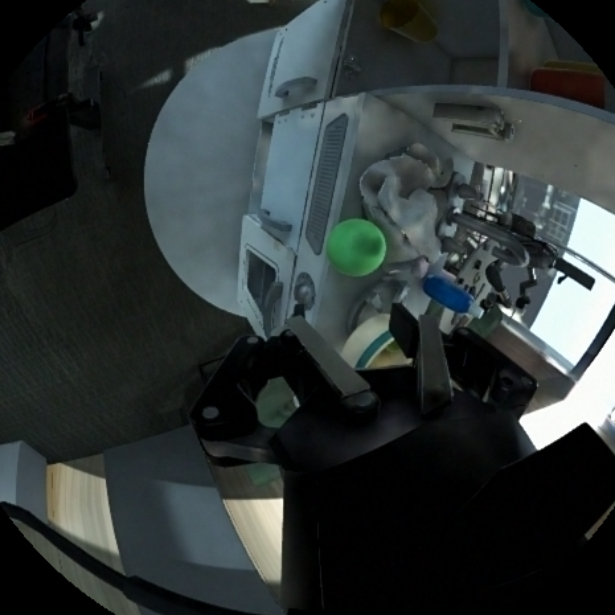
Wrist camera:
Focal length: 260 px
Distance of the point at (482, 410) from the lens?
about 7cm

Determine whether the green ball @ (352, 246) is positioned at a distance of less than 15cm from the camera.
no

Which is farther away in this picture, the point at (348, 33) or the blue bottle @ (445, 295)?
the blue bottle @ (445, 295)

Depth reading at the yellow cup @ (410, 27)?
about 19cm

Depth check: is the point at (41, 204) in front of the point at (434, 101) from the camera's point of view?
no

